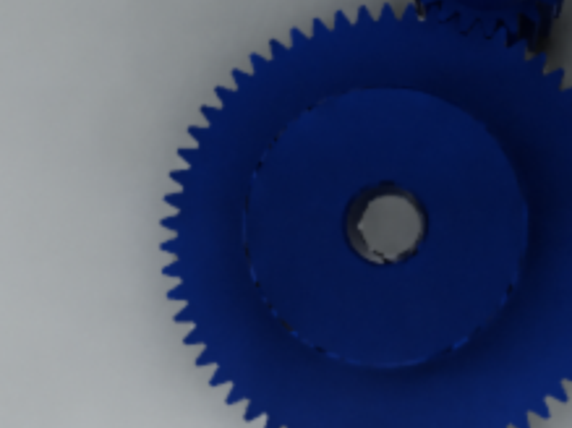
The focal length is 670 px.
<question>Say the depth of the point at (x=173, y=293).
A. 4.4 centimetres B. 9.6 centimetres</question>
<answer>B. 9.6 centimetres</answer>
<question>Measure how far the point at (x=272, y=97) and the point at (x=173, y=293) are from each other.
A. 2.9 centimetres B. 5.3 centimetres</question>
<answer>A. 2.9 centimetres</answer>
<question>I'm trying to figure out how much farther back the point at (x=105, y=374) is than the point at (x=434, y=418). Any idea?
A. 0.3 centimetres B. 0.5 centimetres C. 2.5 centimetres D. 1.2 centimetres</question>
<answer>C. 2.5 centimetres</answer>
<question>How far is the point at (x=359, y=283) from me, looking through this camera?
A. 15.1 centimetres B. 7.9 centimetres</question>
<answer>B. 7.9 centimetres</answer>
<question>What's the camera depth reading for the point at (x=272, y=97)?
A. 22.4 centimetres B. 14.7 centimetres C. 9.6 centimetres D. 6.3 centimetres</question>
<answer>C. 9.6 centimetres</answer>
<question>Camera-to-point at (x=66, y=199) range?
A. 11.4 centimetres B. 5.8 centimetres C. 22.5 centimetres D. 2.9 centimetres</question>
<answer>A. 11.4 centimetres</answer>
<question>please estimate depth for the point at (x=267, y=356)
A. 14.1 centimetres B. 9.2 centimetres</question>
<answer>B. 9.2 centimetres</answer>
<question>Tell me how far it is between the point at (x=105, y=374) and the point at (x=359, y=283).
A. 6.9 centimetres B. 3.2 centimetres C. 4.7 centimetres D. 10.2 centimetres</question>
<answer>C. 4.7 centimetres</answer>
